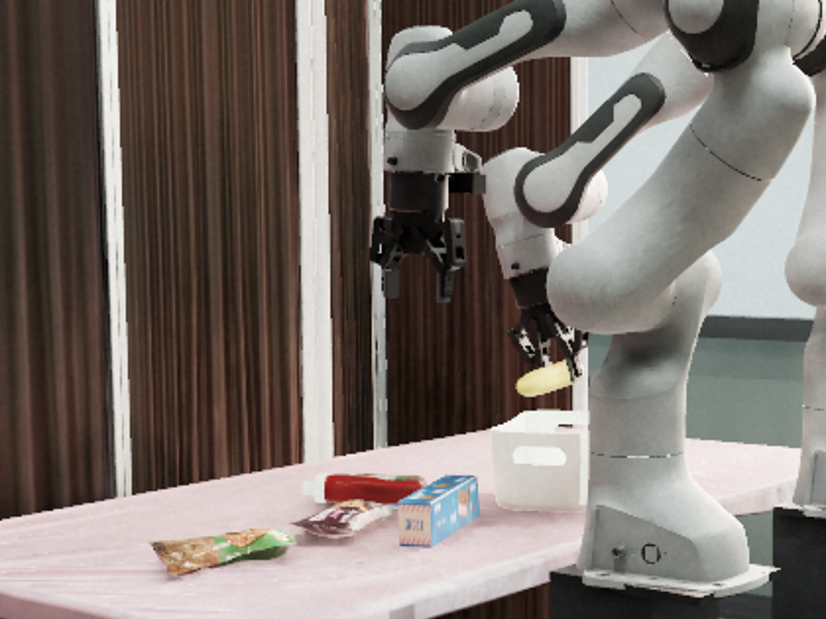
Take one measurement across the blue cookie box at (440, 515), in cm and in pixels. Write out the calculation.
Real span ≈ 7.2 cm
Edges: (424, 487), (452, 534)
Apparent span = √((452 − 424)² + (534 − 487)²) = 55 px
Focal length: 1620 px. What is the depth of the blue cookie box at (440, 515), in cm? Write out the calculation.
Distance from the camera = focal length × real span / apparent span = 1620 × 7.2 / 55 = 212.1 cm
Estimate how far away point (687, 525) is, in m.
1.779
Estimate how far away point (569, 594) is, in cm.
185.8
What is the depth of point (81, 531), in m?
2.144
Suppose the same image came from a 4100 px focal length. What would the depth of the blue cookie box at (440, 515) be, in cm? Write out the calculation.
Distance from the camera = focal length × real span / apparent span = 4100 × 7.2 / 55 = 536.7 cm
